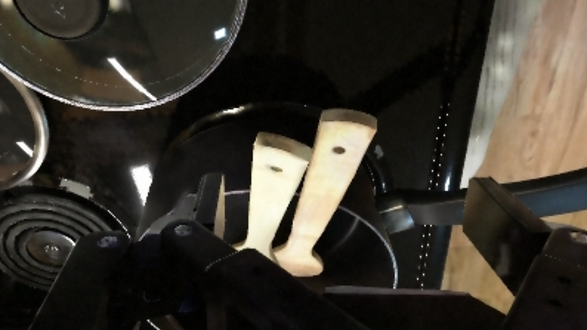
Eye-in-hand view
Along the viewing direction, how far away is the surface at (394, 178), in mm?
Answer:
419 mm
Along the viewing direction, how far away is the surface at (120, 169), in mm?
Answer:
391 mm
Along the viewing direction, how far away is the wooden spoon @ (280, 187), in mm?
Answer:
237 mm
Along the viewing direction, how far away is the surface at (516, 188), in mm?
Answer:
296 mm
